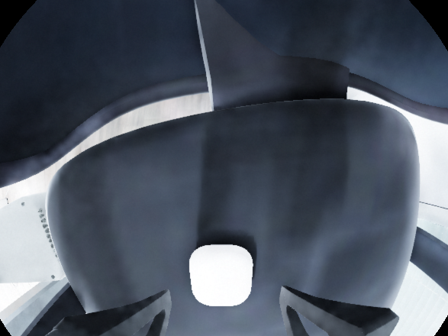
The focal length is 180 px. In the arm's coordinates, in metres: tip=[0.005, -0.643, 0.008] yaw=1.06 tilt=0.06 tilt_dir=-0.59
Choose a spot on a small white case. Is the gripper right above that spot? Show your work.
Small white case: at (215, 282)
Spot straight below the gripper: (225, 276)
Offset right in the picture: about -0.008 m
Offset up in the picture: about -0.007 m
Picture right, in the arm's axes = (cos(yaw), sin(yaw)) = (cos(1.06), sin(1.06)) = (0.489, 0.872)
Picture up, in the arm's axes = (-sin(yaw), cos(yaw)) = (-0.872, 0.489)
Move = offset right * picture right + offset up * picture up = -0.008 * (0.489, 0.872) + (-0.007) * (-0.872, 0.489) = (0.002, -0.010) m
Goal = tip + move = (0.005, -0.643) + (0.002, -0.010) = (0.007, -0.653) m
Distance to move = sqrt(0.002^2 + (-0.010)^2) = 0.010 m
Lined up (within 0.02 m)? 0.010 < 0.02, so yes
